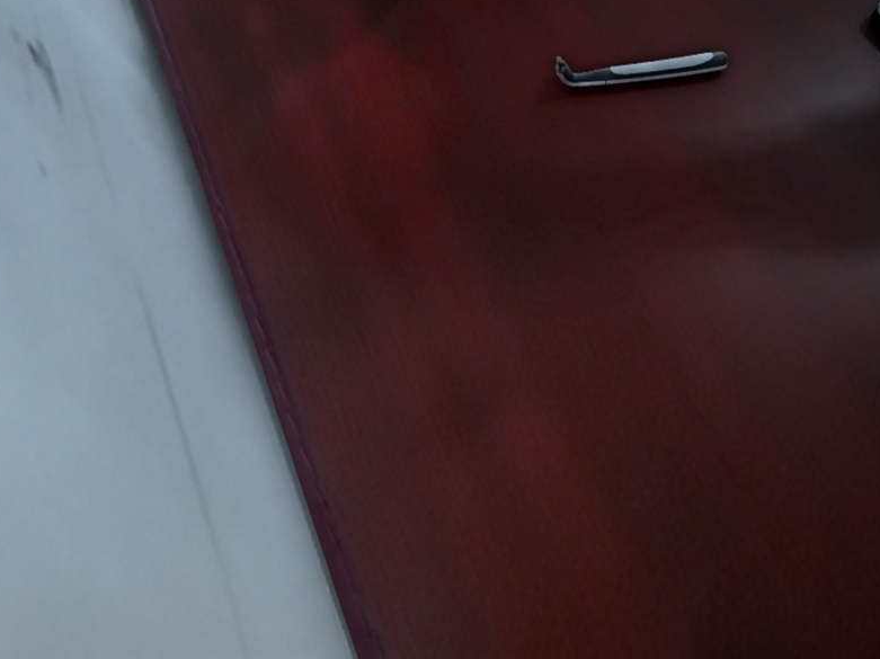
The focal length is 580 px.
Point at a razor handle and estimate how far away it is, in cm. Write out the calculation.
Location: (665, 71)
Edges: (556, 72), (724, 67)
Size in pixels = sqrt((724 - 556)**2 + (72 - 67)**2) = 168 px
Physical size ~ 11.7 cm
Depth = focal length * physical size / size in pixels = 580 * 11.7 / 168 = 40.4 cm
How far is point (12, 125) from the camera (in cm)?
33.7
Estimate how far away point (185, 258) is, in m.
0.471
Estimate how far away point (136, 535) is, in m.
0.271
